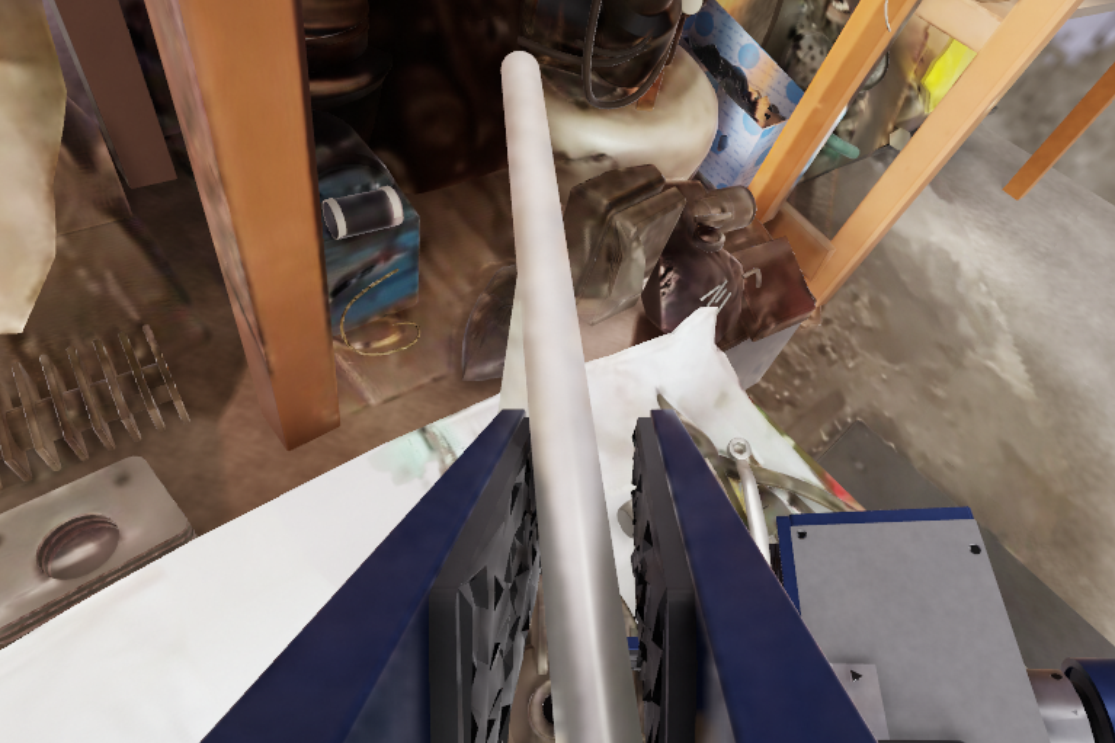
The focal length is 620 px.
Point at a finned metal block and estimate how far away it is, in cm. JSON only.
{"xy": [39, 425], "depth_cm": 51.5}
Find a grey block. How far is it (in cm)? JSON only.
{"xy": [634, 236], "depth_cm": 64.6}
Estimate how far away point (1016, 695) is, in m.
0.224
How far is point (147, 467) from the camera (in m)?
0.507
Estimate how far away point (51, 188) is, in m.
0.257
